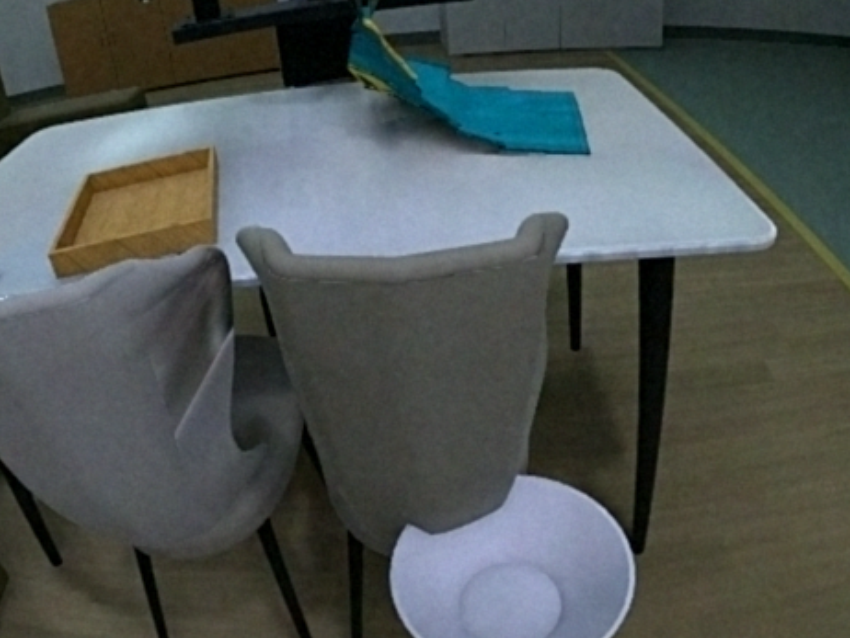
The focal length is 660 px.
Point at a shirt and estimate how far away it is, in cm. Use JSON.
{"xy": [538, 127], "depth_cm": 107.1}
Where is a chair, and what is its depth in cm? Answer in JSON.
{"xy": [120, 456], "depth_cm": 61.9}
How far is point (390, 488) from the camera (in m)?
0.623
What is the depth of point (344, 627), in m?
1.134
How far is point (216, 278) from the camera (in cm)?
65.9
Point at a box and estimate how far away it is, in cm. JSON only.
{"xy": [96, 234], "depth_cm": 89.9}
